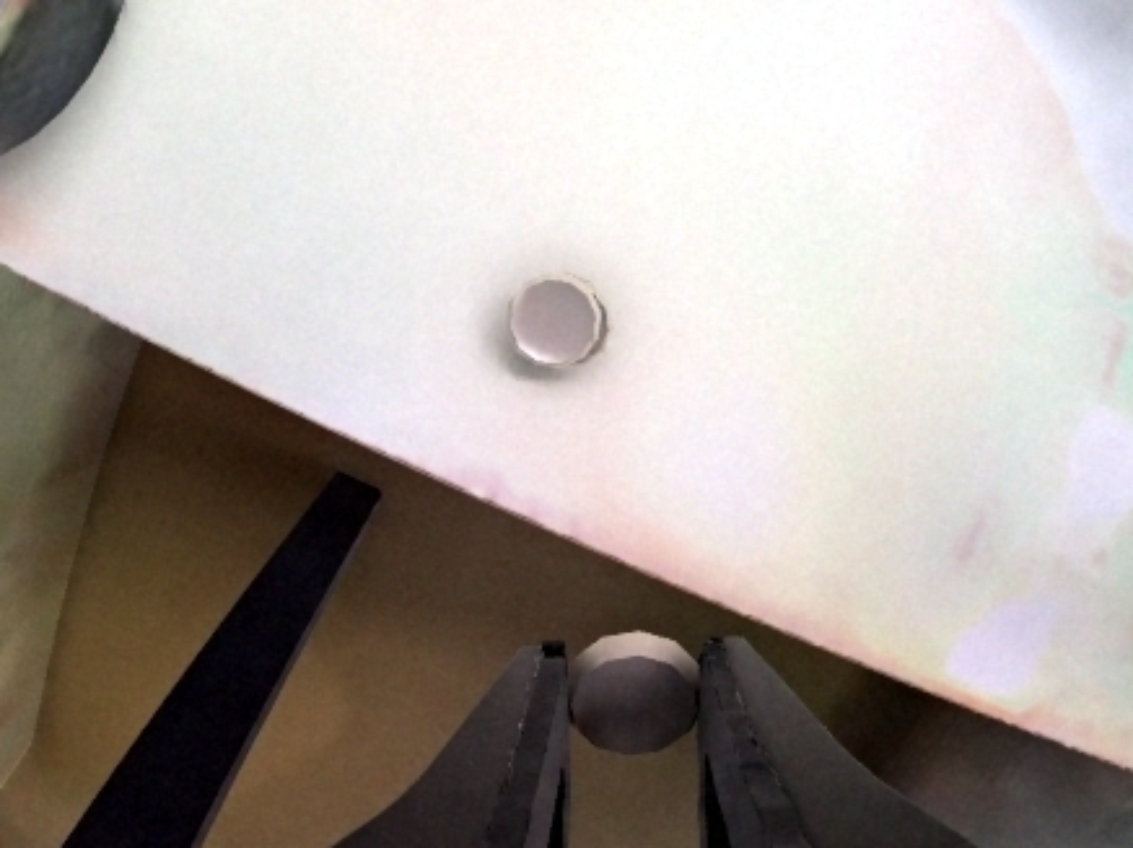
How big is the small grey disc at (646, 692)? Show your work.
True span ≈ 1.5 cm
Opposite edges: (568, 692), (699, 692)
Span in the image = 699 - 568 = 131 px
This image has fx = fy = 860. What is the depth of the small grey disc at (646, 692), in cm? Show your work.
Depth = focal length * true span / span in the image = 860 * 1.5 / 131 = 9.8 cm
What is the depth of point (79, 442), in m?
0.80
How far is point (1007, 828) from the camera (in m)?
0.68
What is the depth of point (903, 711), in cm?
93.3
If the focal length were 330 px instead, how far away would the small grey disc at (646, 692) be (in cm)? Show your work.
Depth = focal length * true span / span in the image = 330 * 1.5 / 131 = 3.8 cm
